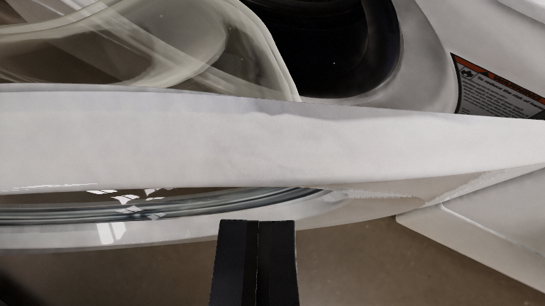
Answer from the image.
Would lining up on the spot at pixel x=461, y=105 mean heading right? -> Yes.
Along the approach direction, how far must the gripper still advance to reach the spot at pixel x=461, y=105 (cm)? -> 27.6 cm.
Quick check: fingertips to the spot at pixel x=447, y=172, along the approach axis, how far (cm)? -> 16.0 cm.
how far is the spot at pixel x=376, y=56 away from the gripper tips
Give it in cm. -> 35.0 cm.
Give the horizontal offset in the image from the fingertips to the spot at pixel x=447, y=172. Give it in cm. -> Right by 9.1 cm.
